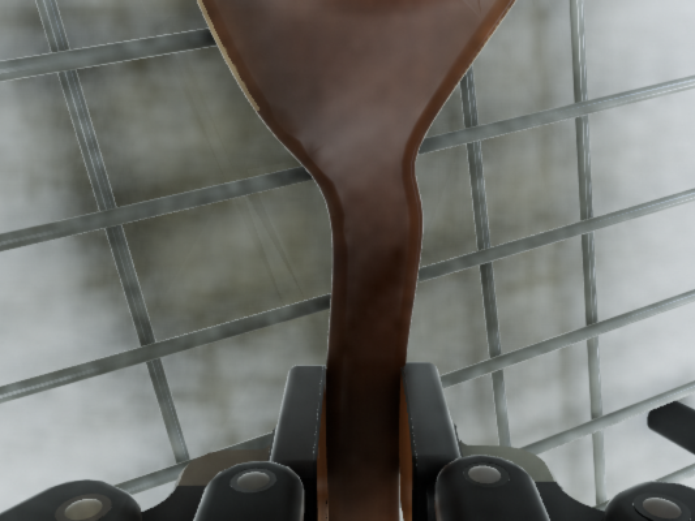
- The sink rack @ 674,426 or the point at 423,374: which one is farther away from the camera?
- The sink rack @ 674,426.
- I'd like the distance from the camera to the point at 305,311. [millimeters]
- Approx. 130 millimeters.
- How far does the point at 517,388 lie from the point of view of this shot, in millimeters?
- Approx. 191 millimeters.
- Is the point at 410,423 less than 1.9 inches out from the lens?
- No.
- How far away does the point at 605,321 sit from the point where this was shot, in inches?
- Approx. 6.2 inches.
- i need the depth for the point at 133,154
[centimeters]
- Approx. 14.2 centimeters.
